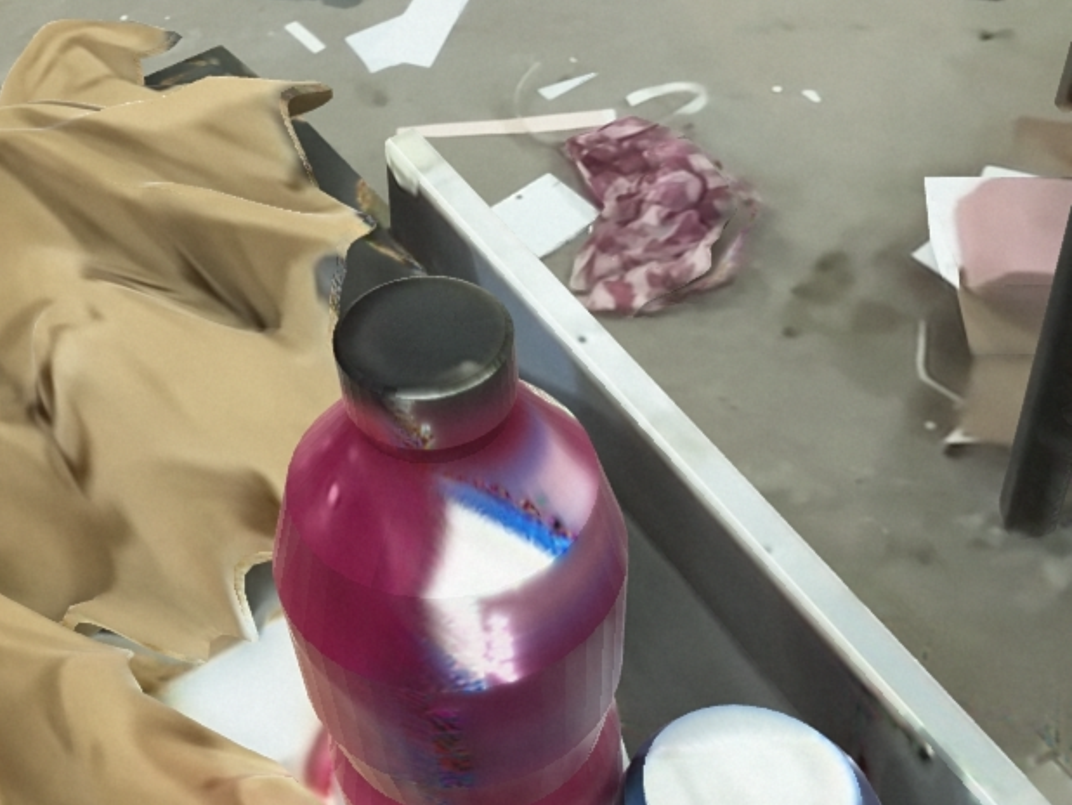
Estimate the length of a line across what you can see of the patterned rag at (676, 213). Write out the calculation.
Actual size ≈ 15.8 cm
Opposite edges: (598, 215), (735, 212)
Size in pixels = sqrt((735 - 598)^2 + (215 - 212)^2) = 137 px
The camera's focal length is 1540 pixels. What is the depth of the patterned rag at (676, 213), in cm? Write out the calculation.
Distance from the camera = focal length * actual size / size in pixels = 1540 * 15.8 / 137 = 177.6 cm
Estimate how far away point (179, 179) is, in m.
0.666
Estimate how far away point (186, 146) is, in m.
0.670
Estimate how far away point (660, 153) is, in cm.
180.1
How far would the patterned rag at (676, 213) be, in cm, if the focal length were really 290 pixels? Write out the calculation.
Distance from the camera = focal length * actual size / size in pixels = 290 * 15.8 / 137 = 33.4 cm
